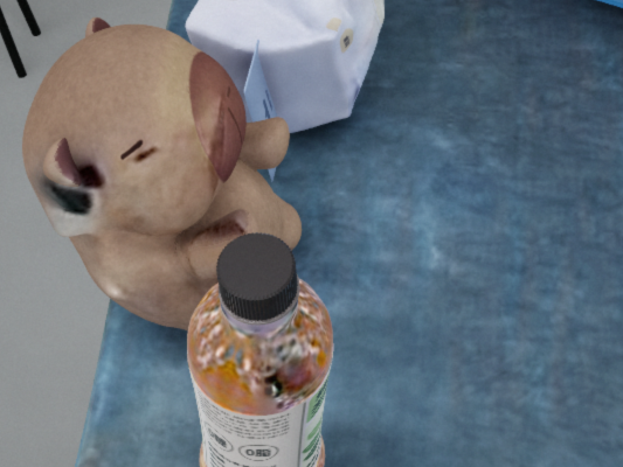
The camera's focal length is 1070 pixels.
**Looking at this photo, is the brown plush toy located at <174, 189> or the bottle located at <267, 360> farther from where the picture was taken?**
the brown plush toy

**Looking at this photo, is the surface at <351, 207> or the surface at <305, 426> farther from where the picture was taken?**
the surface at <351, 207>

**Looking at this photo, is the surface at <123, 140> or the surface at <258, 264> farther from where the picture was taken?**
the surface at <123, 140>

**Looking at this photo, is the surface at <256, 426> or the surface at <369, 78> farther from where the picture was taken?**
the surface at <369, 78>

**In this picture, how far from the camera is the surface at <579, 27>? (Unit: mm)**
about 751mm

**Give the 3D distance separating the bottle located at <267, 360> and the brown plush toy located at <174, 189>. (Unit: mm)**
about 119mm

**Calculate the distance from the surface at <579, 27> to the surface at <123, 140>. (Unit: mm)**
about 388mm

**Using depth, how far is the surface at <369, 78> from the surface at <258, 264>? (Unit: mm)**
about 349mm

